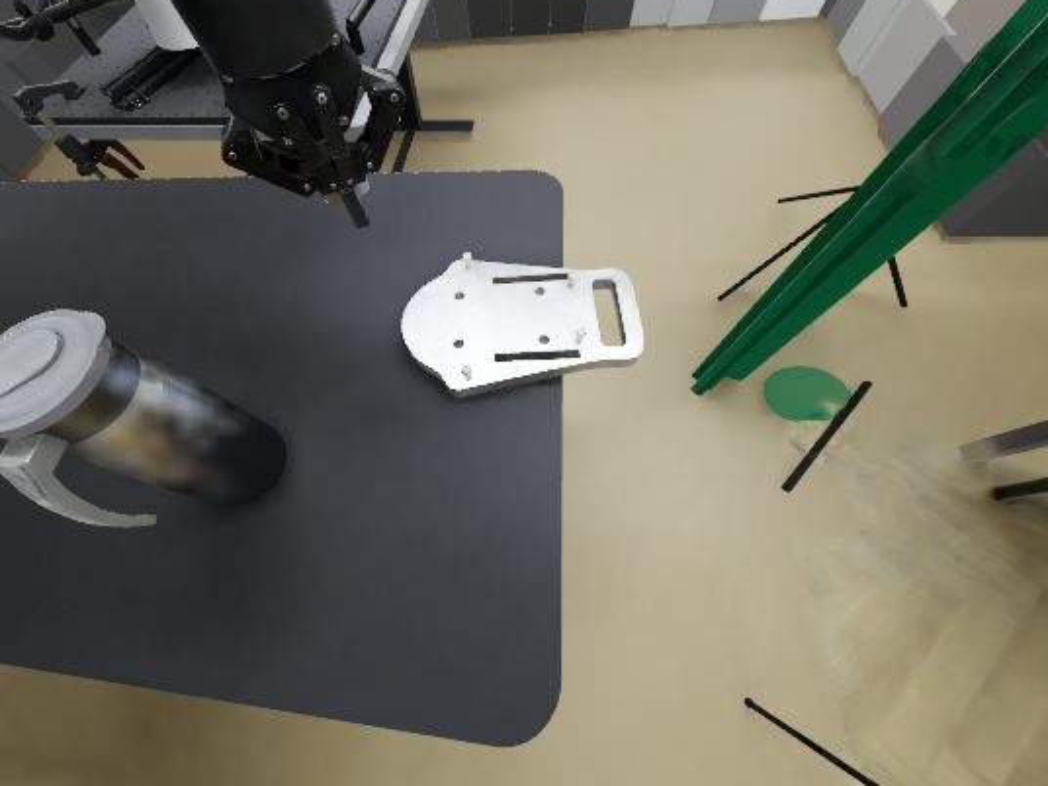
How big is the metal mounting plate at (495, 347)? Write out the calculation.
True size ≈ 28.2 cm
Edges: (402, 335), (635, 293)
Apparent size = √((635 - 402)² + (335 - 293)²) = 237 px
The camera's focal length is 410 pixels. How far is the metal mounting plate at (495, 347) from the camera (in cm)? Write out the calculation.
Distance = focal length · true size / apparent size = 410 · 28.2 / 237 = 48.8 cm
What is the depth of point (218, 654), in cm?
38.2
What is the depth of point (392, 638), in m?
0.373
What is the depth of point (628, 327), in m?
0.469
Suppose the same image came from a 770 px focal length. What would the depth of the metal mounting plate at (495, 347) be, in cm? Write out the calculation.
Distance = focal length · true size / apparent size = 770 · 28.2 / 237 = 91.6 cm
